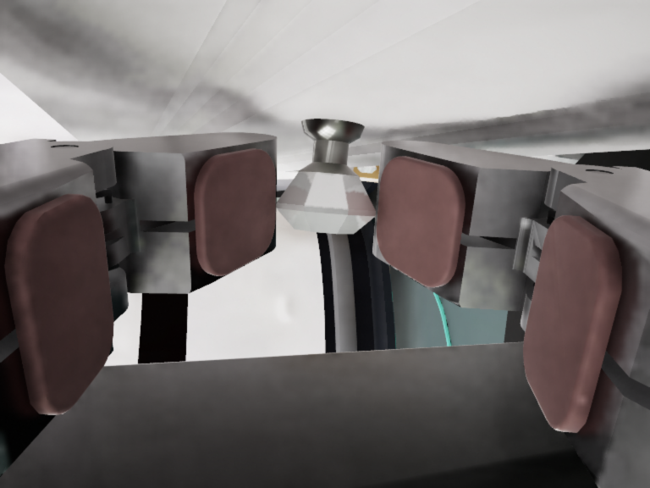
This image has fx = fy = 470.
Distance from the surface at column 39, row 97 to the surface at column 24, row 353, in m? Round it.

0.10m

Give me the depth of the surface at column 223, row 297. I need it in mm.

1082mm

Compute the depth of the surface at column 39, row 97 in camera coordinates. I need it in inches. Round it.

5in

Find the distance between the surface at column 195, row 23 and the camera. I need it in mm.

60mm

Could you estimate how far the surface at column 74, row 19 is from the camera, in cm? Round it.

6cm

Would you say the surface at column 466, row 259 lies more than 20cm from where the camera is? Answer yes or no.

no

